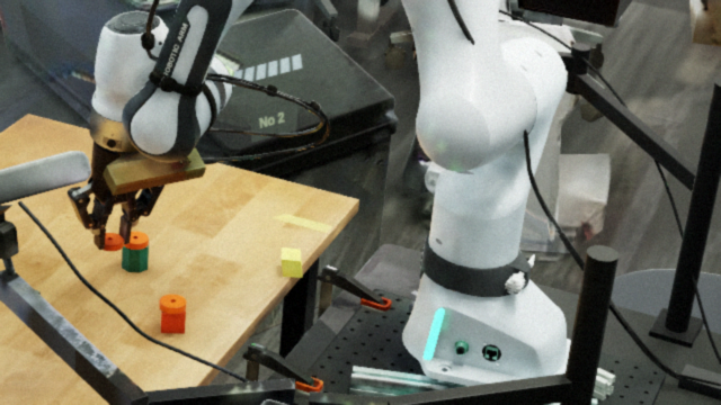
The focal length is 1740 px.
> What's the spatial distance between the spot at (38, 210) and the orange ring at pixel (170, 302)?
38 cm
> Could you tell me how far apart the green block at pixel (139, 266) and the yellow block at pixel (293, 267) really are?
22 cm
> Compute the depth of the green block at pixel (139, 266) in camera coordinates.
248 cm
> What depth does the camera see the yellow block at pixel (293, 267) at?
251 cm
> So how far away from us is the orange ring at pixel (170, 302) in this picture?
235 cm
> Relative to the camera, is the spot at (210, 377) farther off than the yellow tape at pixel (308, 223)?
no
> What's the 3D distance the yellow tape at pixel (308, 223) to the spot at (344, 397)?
98 cm
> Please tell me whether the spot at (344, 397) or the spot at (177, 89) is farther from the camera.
the spot at (177, 89)
